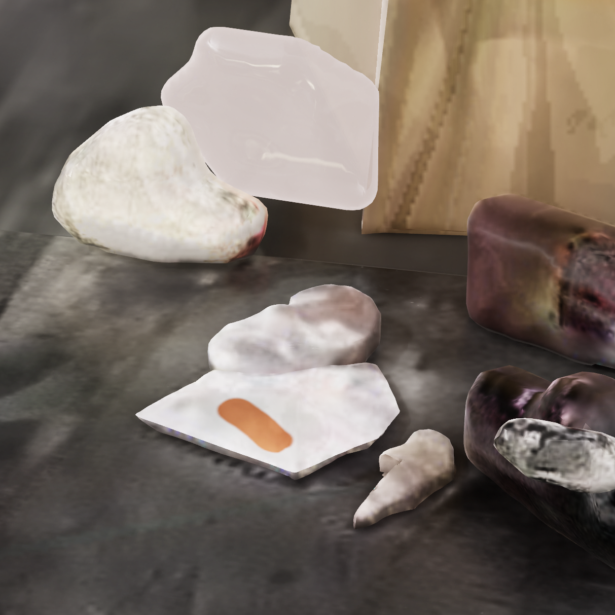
Is it the case that the point at 601,470 is closer to the camera than the white packet @ 320,402?
yes

At what distance from the camera does the dark maroon block @ 538,293 appear (mm)?
1088 mm

Which is at a greater distance from the camera, the point at 35,35 or the point at 43,494?
the point at 35,35

The point at 198,496: less than 510 mm from camera?
no

Check: the point at 177,8 nearer than 670 mm to camera?
no

Along the viewing direction, how far away is the point at 605,458 (mm)?
904 mm

If I drew a straight line from the white packet @ 320,402 to the dark maroon block @ 538,293, how long would it be (mm)?
114 mm

Depth of the point at 347,47 from the viewer (mm)?
1287 mm

